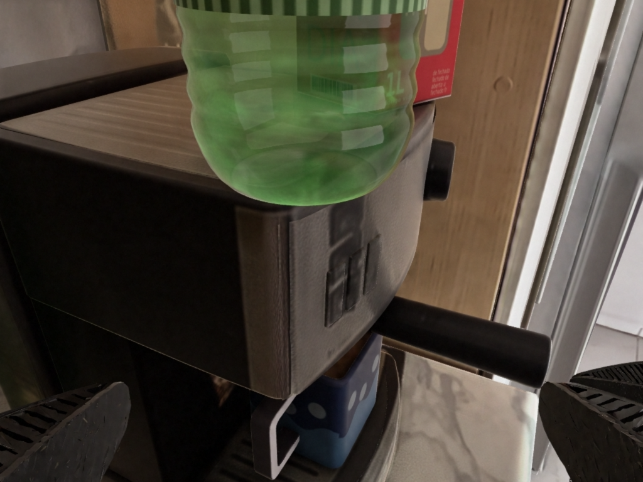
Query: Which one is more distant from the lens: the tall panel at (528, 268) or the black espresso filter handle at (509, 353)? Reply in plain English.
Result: The tall panel, by depth.
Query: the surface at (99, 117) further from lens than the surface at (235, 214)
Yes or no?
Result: yes
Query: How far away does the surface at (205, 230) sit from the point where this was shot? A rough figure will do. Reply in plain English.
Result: Around 18 cm.
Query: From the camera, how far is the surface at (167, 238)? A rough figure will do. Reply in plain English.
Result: The depth is 19 cm.
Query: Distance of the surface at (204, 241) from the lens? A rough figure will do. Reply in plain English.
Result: Somewhere near 18 cm.
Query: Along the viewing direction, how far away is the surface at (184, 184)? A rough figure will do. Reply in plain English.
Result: Roughly 18 cm from the viewpoint.
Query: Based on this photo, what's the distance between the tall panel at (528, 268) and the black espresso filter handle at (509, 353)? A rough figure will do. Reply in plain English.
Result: Looks like 25 cm.
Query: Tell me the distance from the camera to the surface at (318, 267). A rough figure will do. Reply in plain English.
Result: Around 19 cm.
